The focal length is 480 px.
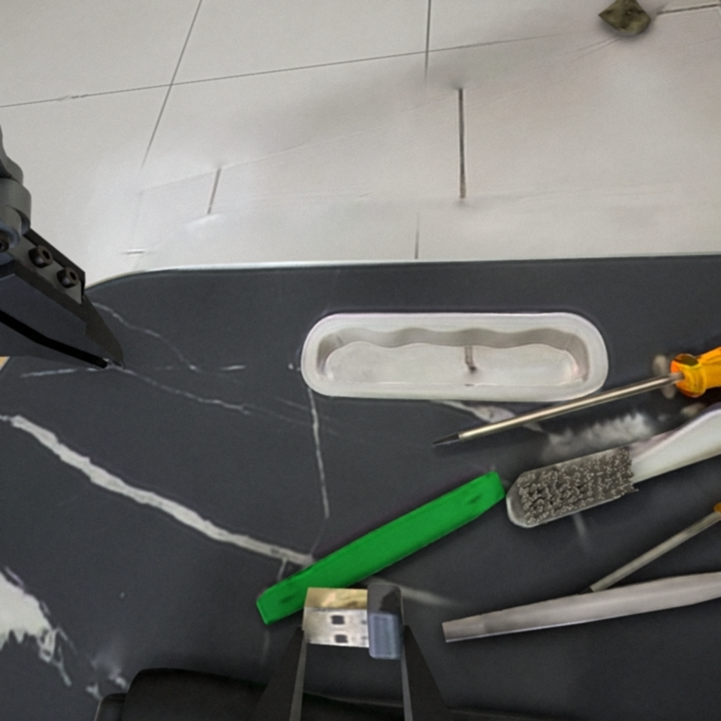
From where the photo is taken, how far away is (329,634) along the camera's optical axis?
100mm

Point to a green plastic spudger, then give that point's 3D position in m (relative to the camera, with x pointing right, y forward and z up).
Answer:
(424,520), at (0.021, 0.158, -0.053)

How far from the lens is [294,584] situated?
157mm

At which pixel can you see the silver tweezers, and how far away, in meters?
[584, 607], 0.137 meters

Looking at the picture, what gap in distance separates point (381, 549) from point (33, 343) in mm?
125

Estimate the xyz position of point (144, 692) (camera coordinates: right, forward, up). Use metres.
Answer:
(-0.058, 0.128, -0.089)

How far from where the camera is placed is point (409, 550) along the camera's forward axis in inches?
6.09

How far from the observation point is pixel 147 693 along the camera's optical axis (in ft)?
0.419

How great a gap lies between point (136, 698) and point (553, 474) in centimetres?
13.2

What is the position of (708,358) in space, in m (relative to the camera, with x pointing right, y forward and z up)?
(0.111, 0.153, 0.001)

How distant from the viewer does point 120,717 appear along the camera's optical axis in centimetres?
12.5

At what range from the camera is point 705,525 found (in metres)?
0.141

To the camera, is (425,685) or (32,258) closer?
(425,685)

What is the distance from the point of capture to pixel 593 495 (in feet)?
0.482

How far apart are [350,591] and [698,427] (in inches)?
4.83

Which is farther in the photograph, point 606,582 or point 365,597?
point 606,582

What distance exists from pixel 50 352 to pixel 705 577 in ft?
0.667

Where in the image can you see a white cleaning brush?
(558,482)

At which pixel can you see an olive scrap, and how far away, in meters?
(631,17), 0.598 meters

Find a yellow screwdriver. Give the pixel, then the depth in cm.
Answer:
(707, 370), 15.1 cm

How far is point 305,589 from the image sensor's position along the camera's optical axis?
15.6cm

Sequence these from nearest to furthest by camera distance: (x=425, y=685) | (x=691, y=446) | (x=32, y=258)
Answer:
(x=425, y=685) < (x=32, y=258) < (x=691, y=446)

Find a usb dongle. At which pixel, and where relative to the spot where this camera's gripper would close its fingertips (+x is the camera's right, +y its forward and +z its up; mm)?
(329,624), offset (-5, -7, 5)
